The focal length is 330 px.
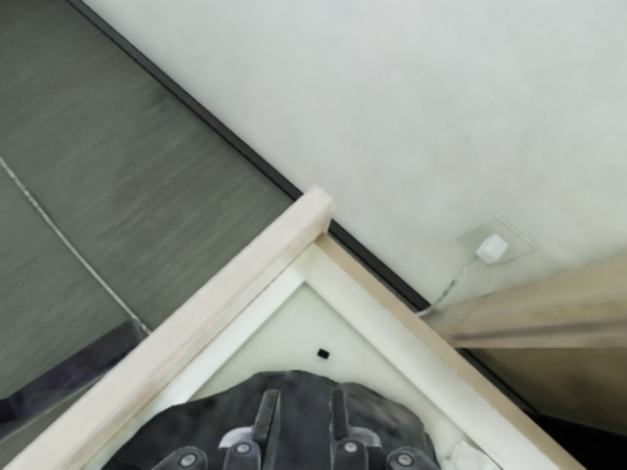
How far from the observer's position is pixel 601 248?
376 millimetres

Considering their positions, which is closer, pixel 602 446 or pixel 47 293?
pixel 602 446

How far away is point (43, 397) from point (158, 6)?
2.804 ft

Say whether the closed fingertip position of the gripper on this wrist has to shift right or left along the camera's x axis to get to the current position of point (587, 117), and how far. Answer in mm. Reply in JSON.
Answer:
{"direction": "right", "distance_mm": 250}

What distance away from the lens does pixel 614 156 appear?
0.298 m

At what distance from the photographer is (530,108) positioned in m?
0.321

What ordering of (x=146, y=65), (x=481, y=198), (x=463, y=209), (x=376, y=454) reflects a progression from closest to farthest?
(x=376, y=454)
(x=481, y=198)
(x=463, y=209)
(x=146, y=65)

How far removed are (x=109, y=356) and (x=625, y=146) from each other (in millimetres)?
910

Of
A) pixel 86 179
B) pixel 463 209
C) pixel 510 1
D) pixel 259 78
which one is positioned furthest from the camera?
pixel 86 179

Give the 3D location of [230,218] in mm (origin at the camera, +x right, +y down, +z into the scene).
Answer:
(-235, -46, 951)

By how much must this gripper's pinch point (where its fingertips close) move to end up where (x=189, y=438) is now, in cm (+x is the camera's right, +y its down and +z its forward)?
(-8.7, 6.4, 8.2)

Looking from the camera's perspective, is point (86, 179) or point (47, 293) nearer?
point (47, 293)

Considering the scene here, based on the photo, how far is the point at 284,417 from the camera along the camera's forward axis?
0.287 metres

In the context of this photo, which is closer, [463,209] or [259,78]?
[463,209]

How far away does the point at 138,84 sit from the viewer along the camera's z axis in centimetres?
106.5

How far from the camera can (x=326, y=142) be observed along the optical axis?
0.633m

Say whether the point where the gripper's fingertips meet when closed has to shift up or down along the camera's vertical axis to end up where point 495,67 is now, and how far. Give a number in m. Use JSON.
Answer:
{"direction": "up", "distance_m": 0.249}

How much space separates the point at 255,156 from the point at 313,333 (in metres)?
0.703

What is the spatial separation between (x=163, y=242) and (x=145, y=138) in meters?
0.337

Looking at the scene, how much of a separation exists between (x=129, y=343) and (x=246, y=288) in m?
0.692

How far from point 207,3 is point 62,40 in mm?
840

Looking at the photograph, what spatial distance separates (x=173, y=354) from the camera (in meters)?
0.176

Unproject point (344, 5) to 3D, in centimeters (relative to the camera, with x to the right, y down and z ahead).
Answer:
(3.6, -26.9, 38.8)

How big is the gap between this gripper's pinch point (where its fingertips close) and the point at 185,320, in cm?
7.8

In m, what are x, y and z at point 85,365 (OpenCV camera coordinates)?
(-0.486, 0.280, 0.721)

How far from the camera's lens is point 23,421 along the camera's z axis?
2.235 feet

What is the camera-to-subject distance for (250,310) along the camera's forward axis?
0.245 meters
